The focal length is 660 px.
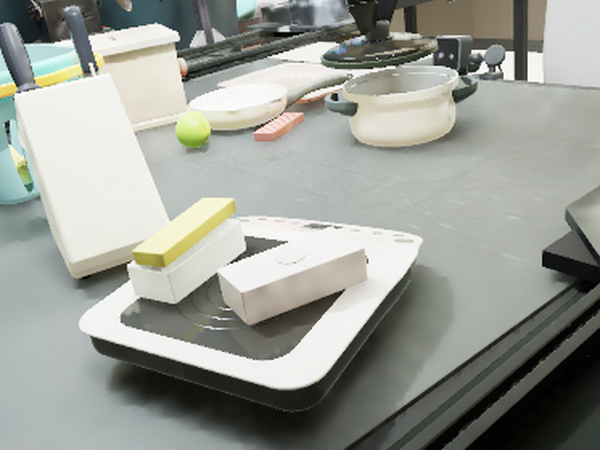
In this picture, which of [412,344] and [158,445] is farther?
[412,344]

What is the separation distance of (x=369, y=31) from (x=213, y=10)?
81.7 cm

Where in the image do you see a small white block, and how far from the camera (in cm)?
(176, 277), 36.5 cm

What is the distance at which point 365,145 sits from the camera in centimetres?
67.7

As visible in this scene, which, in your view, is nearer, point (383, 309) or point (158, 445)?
point (158, 445)

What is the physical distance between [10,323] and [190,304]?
156 millimetres

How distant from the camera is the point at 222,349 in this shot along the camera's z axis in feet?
1.056

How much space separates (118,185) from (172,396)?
190mm

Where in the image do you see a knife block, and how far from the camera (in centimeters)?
(86, 216), 46.9 centimeters

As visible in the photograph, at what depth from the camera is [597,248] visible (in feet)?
1.232

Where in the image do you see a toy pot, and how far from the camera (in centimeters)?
(415, 110), 63.2 centimeters

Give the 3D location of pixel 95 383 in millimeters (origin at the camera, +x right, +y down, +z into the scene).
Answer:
(-114, 89, 368)

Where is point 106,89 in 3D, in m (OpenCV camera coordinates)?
(-0.144, -0.101, 0.495)

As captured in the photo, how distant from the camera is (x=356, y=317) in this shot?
13.07 inches

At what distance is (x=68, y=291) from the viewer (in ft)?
1.554

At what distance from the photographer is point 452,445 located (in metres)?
0.264

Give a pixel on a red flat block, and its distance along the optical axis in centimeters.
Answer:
(288, 118), 77.3 centimeters

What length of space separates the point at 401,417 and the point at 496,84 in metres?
0.602

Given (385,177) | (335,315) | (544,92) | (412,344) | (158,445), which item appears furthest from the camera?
(544,92)

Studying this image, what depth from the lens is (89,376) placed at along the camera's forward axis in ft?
1.227

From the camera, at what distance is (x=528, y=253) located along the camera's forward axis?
43.3cm
